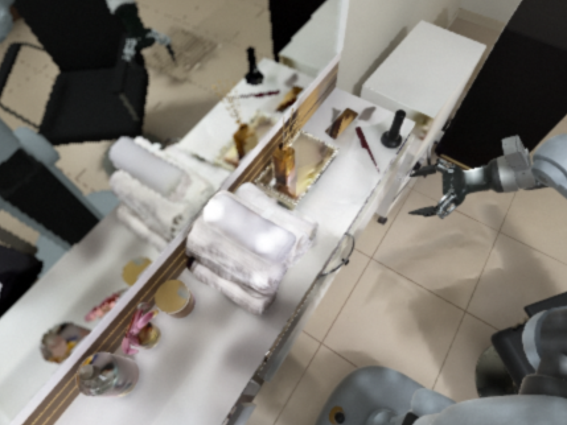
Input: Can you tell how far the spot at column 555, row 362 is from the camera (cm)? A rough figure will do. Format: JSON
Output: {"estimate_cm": 43}
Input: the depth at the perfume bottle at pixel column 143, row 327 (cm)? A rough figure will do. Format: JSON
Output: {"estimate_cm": 76}
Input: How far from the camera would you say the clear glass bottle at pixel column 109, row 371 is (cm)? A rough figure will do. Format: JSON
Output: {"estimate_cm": 68}
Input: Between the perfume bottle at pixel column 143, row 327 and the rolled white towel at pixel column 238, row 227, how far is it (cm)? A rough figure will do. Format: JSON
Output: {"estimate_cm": 31}
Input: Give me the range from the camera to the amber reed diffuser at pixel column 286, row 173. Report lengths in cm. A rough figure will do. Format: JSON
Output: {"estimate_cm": 96}
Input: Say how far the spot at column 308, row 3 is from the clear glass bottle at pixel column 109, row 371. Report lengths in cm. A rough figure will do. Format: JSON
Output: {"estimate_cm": 89}
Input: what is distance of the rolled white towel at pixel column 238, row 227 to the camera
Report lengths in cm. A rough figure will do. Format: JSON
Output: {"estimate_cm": 72}
